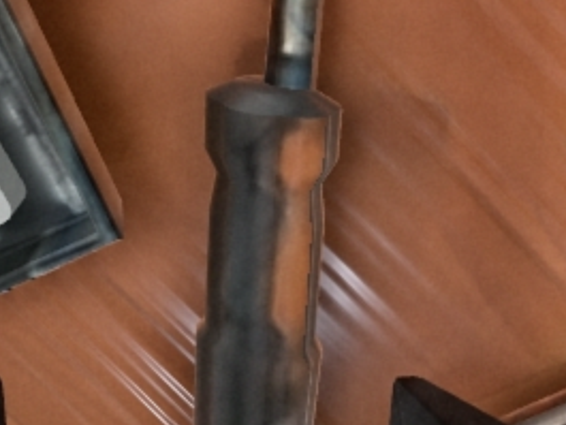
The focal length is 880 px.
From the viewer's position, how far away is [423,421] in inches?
3.30

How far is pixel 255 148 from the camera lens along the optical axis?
0.403 feet

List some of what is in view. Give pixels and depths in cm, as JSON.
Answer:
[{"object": "black handled screwdriver", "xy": [238, 355], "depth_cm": 13.6}]

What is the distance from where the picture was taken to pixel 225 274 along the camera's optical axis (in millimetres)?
134

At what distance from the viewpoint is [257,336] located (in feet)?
0.44

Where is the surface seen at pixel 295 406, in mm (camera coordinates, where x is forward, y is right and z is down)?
(139, 2, 30)

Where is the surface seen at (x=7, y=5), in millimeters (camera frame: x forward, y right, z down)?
(110, -36, -27)

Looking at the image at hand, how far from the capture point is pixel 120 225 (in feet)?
0.41

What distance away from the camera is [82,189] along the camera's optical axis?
0.393ft

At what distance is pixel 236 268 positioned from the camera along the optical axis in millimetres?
132

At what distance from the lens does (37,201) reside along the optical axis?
0.13 m
